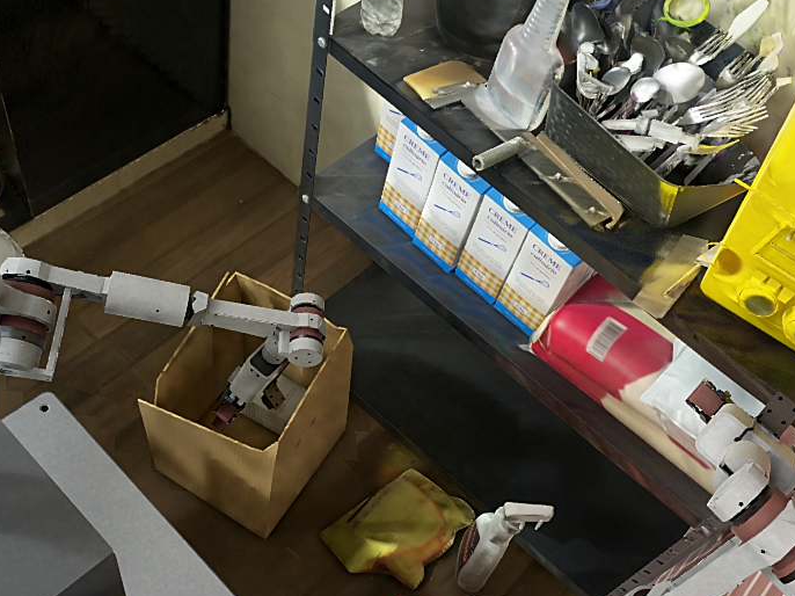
The real width of the yellow cloth at pixel (407, 533) is about 0.21 meters.
The estimated distance from the cream carton at pixel (418, 167) to the clear spray bottle at pixel (529, 67) is 0.26 meters.
Judging by eye, the clear spray bottle at pixel (529, 67) is 1.06 meters from the camera.
When the cream carton at pixel (418, 167) and the yellow cloth at pixel (407, 533) are compared by distance to the camera, the closer is the cream carton.
